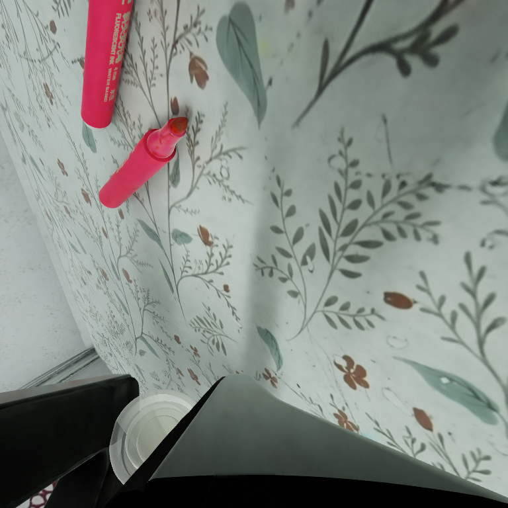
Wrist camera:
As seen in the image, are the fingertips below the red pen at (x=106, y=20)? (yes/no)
yes

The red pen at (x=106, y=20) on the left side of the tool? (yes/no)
yes

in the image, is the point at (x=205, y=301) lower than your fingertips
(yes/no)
no

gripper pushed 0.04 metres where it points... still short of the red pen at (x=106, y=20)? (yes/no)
yes

